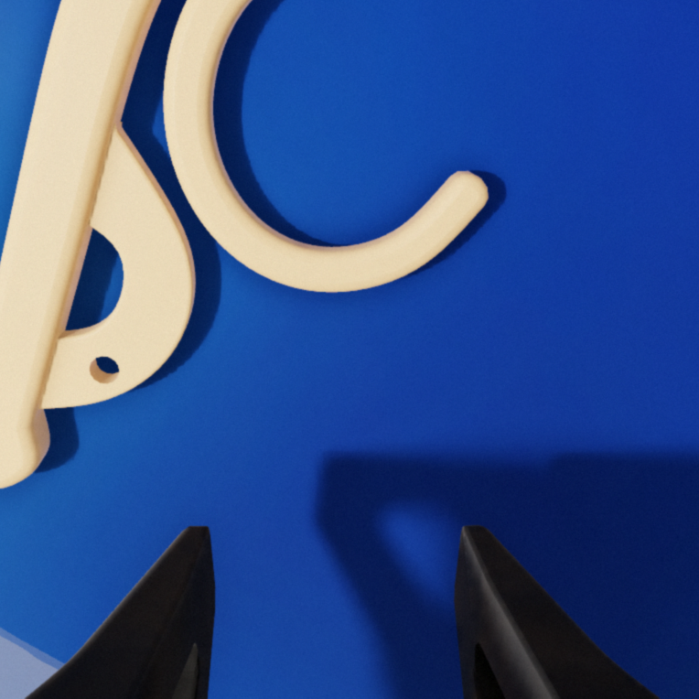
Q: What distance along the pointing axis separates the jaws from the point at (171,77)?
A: Roughly 3.3 cm.
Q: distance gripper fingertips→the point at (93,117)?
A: About 6.9 cm.
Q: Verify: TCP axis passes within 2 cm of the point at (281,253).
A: nope
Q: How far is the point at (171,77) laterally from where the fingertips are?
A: I'd say 2.2 cm left.
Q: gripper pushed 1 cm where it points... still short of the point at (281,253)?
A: yep
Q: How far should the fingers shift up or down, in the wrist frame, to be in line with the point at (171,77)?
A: Should be 5.7 cm up.
